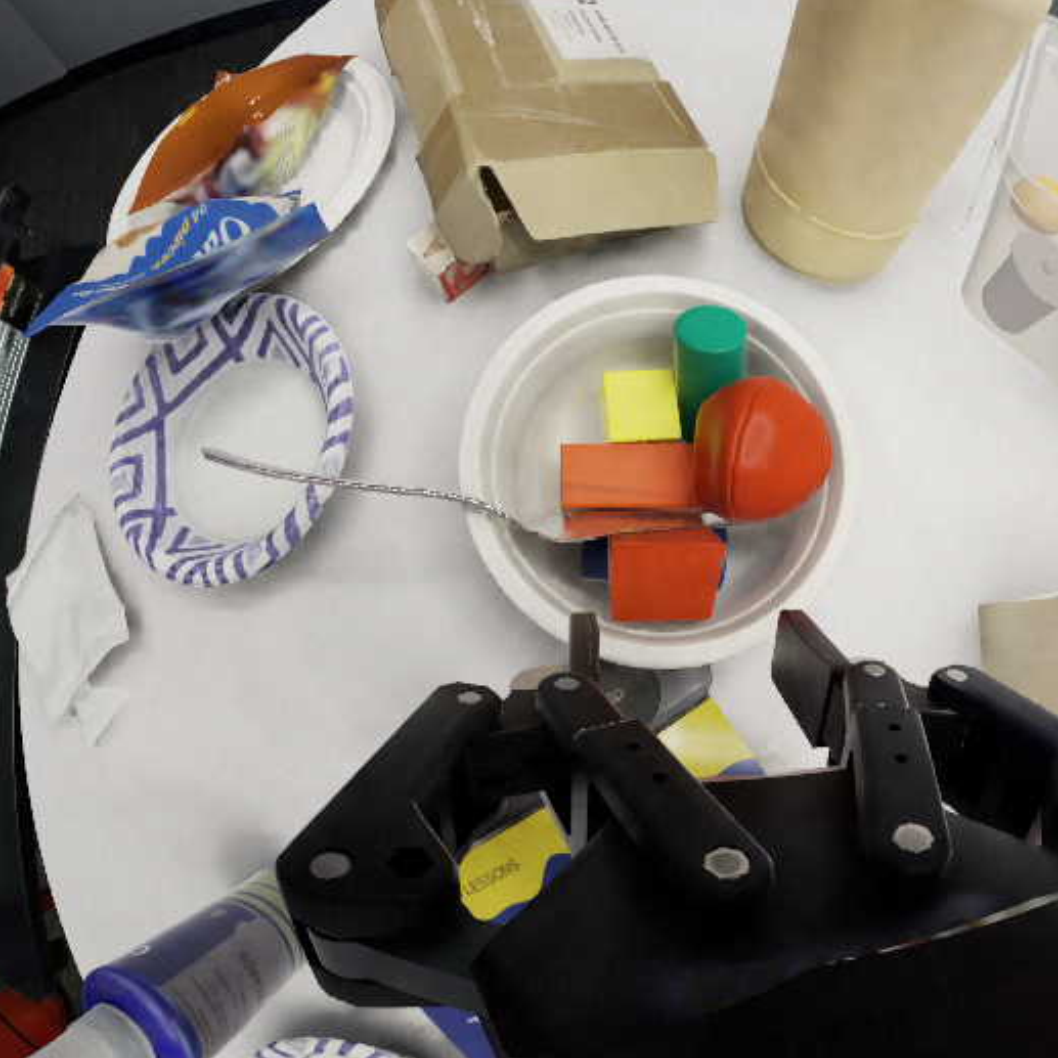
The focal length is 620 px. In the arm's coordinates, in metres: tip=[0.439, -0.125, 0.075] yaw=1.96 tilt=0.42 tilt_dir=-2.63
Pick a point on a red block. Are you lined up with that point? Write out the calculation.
Red block: pixel (664, 578)
Going straight down, the gripper lands at: (663, 636)
Offset right in the image ≈ -0.001 m
Offset up in the image ≈ 0.020 m
Image right, in the arm's axes = (cos(yaw), sin(yaw)) = (cos(1.96), sin(1.96)) = (-0.379, 0.925)
Image up, in the arm's axes = (-sin(yaw), cos(yaw)) = (-0.925, -0.379)
Move = offset right × image right + offset up × image up = -0.001 × (-0.379, 0.925) + 0.020 × (-0.925, -0.379) = (-0.018, -0.009) m
New position = tip + move = (0.439, -0.125) + (-0.018, -0.009) = (0.421, -0.134) m
Length of the move = √((-0.018)² + (-0.009)²) = 0.02012 m
Lined up (within 0.02 m)? 0.02012 ≥ 0.02, so no
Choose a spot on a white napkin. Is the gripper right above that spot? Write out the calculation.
White napkin: pixel (68, 578)
Going straight down, the gripper lands at: (663, 636)
Offset right in the image ≈ -0.339 m
Offset up in the image ≈ 0.015 m
Image right, in the arm's axes = (cos(yaw), sin(yaw)) = (cos(1.96), sin(1.96)) = (-0.379, 0.925)
Image up, in the arm's axes = (-sin(yaw), cos(yaw)) = (-0.925, -0.379)
Move = offset right × image right + offset up × image up = -0.339 × (-0.379, 0.925) + 0.015 × (-0.925, -0.379) = (0.115, -0.319) m
New position = tip + move = (0.439, -0.125) + (0.115, -0.319) = (0.554, -0.444) m
Length of the move = √(0.115² + (-0.319)²) = 0.339 m
Lined up (within 0.02 m)? 0.339 ≥ 0.02, so no
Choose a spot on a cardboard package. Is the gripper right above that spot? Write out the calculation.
Cardboard package: pixel (512, 109)
Going straight down, the gripper lands at: (663, 636)
Offset right in the image ≈ -0.062 m
Offset up in the image ≈ 0.236 m
Image right, in the arm's axes = (cos(yaw), sin(yaw)) = (cos(1.96), sin(1.96)) = (-0.379, 0.925)
Image up, in the arm's axes = (-sin(yaw), cos(yaw)) = (-0.925, -0.379)
Move = offset right × image right + offset up × image up = -0.062 × (-0.379, 0.925) + 0.236 × (-0.925, -0.379) = (-0.195, -0.147) m
New position = tip + move = (0.439, -0.125) + (-0.195, -0.147) = (0.244, -0.272) m
Length of the move = √((-0.195)² + (-0.147)²) = 0.244 m
Lined up (within 0.02 m)? 0.244 ≥ 0.02, so no
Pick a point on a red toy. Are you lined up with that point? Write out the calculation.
Red toy: pixel (758, 445)
Going straight down, the gripper lands at: (663, 636)
Offset right in the image ≈ 0.032 m
Offset up in the image ≈ 0.064 m
Image right, in the arm's axes = (cos(yaw), sin(yaw)) = (cos(1.96), sin(1.96)) = (-0.379, 0.925)
Image up, in the arm's axes = (-sin(yaw), cos(yaw)) = (-0.925, -0.379)
Move = offset right × image right + offset up × image up = 0.032 × (-0.379, 0.925) + 0.064 × (-0.925, -0.379) = (-0.071, 0.005) m
New position = tip + move = (0.439, -0.125) + (-0.071, 0.005) = (0.368, -0.120) m
Length of the move = √((-0.071)² + 0.005²) = 0.071 m
Lined up (within 0.02 m)? 0.071 ≥ 0.02, so no
